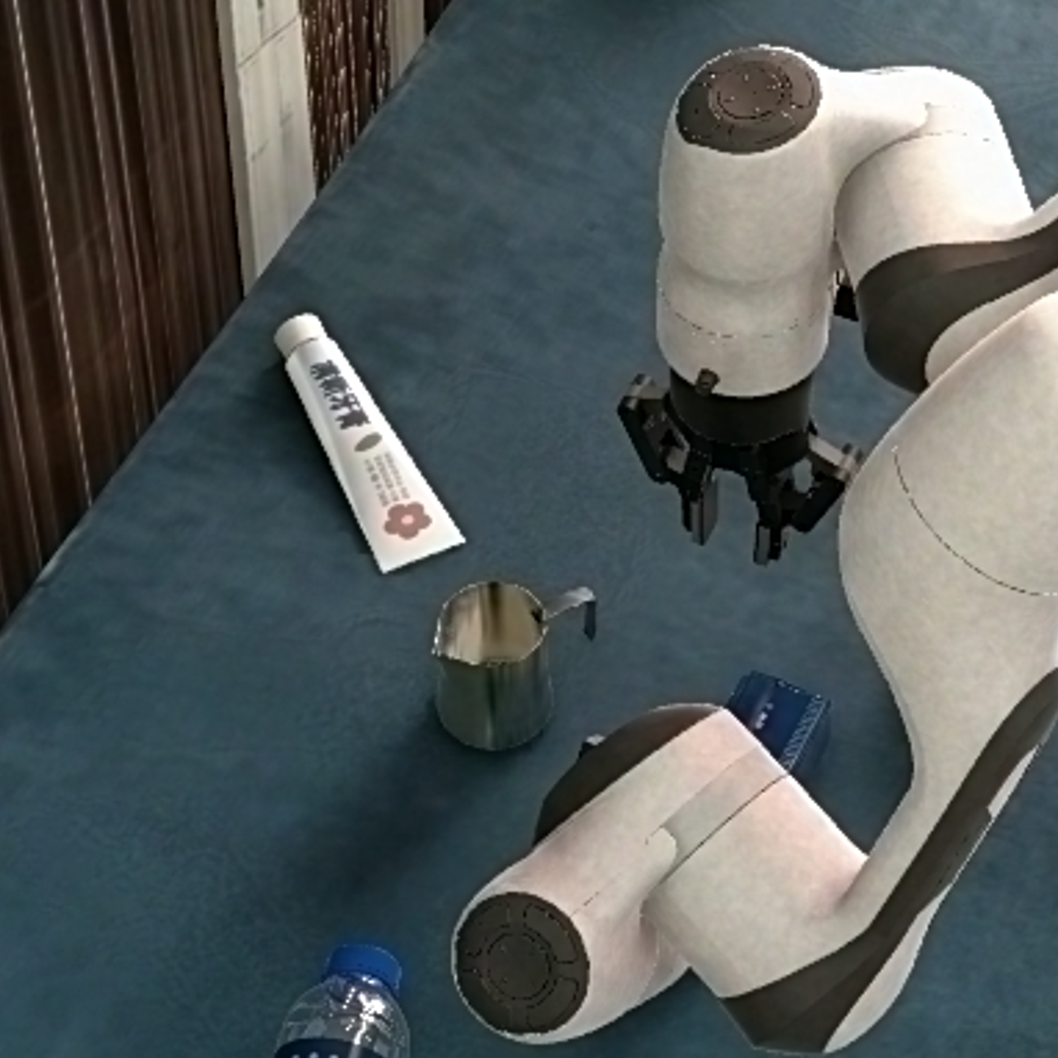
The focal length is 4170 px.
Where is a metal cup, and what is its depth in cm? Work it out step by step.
Pixel: (497, 707)
Endpoints: (506, 747), (518, 587)
Span in the image = sqrt((518 - 506)^2 + (747 - 587)^2) = 160 px
True span ≈ 9.2 cm
Distance from the camera = focal length * true span / span in the image = 4170 * 9.2 / 160 = 239.8 cm
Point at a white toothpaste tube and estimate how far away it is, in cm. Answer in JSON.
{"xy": [425, 530], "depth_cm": 247.2}
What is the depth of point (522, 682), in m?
2.34
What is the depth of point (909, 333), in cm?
199.8
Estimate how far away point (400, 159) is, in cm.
267.2
